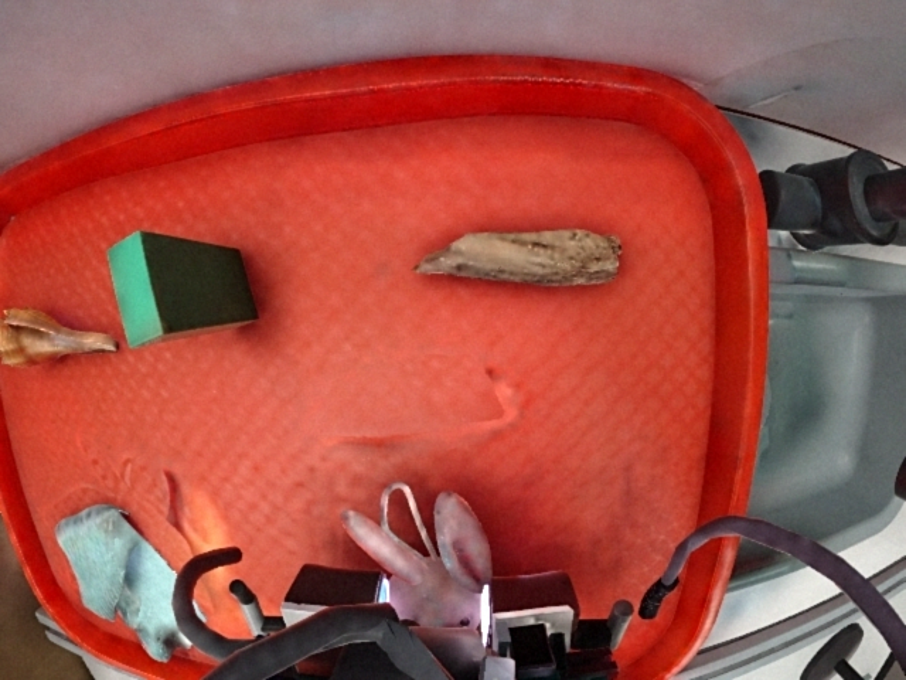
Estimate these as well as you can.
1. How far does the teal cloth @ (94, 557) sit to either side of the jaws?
17.8cm left
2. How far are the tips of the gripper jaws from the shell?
roughly 20.2cm
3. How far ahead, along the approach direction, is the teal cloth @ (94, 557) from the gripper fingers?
roughly 0.6cm
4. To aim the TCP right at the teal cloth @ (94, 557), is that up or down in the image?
down
